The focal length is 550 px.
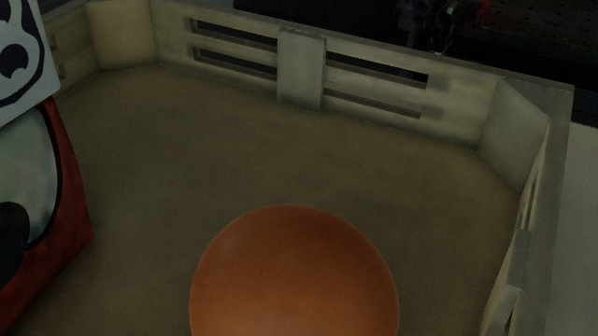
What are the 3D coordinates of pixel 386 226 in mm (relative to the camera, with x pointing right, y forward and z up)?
(43, 274, -29)

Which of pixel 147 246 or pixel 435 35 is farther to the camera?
pixel 435 35

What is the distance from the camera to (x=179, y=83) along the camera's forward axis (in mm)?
373

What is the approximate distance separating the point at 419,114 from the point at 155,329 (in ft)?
0.65

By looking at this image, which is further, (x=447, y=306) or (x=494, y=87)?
(x=494, y=87)

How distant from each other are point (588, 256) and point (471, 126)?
0.09 m

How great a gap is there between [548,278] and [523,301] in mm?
15

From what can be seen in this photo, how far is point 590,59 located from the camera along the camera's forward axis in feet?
1.50

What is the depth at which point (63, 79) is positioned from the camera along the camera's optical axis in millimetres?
351

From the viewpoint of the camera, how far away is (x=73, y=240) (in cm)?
24.5

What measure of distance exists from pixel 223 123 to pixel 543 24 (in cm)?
32.0

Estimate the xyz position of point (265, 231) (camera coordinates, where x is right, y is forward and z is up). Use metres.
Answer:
(-0.010, 0.172, -0.020)

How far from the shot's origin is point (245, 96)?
363mm

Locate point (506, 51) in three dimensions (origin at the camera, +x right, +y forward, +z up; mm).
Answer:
(179, 474, 100)

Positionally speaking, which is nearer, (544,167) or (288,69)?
(544,167)

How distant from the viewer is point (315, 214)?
18.2 cm

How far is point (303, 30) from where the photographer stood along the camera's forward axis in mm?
328

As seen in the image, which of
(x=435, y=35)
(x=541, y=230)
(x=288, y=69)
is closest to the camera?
(x=541, y=230)

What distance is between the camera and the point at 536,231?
0.20 metres

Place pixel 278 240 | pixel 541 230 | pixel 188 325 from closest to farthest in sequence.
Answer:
pixel 278 240, pixel 541 230, pixel 188 325

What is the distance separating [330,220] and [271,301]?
3.6 centimetres

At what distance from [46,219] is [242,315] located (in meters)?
0.11

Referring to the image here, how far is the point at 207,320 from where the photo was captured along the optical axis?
0.17 metres
